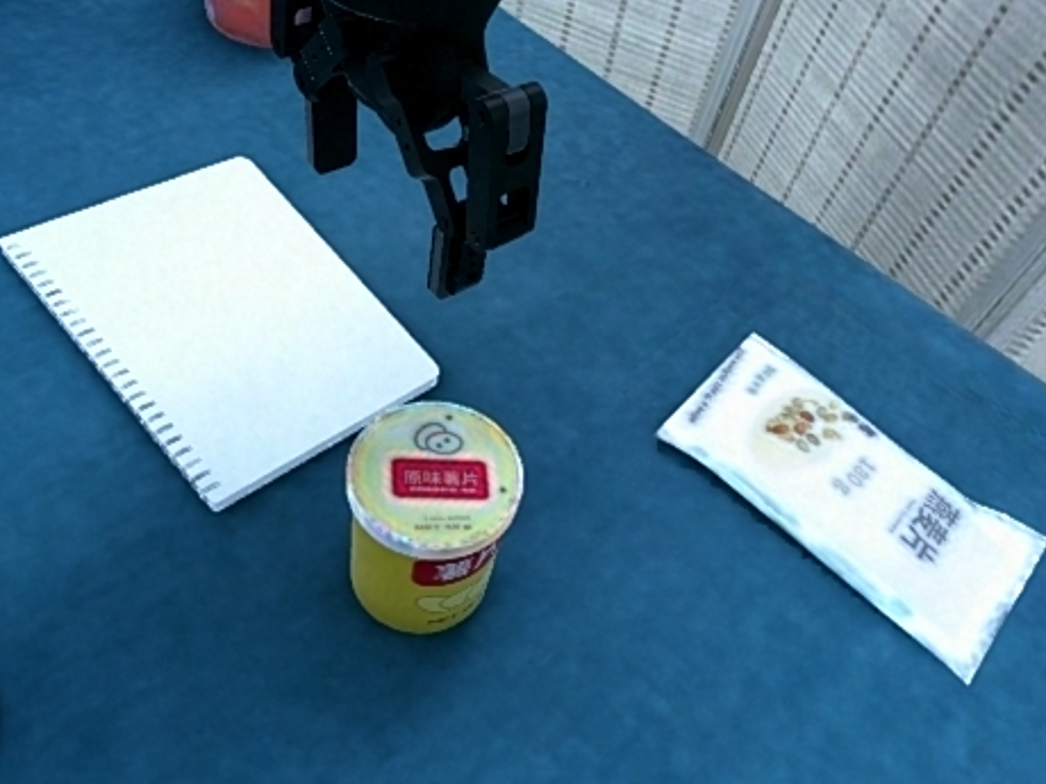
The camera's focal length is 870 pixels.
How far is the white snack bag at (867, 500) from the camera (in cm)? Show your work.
Actual size ≈ 20.8 cm
Edge pixels: (711, 376), (1009, 612)
Size in pixels = √((1009 − 711)² + (612 − 376)²) = 380 px
Depth = focal length × actual size ÷ size in pixels = 870 × 20.8 ÷ 380 = 47.6 cm
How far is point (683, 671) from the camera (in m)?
0.415
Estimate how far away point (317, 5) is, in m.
0.367
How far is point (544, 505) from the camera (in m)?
0.454
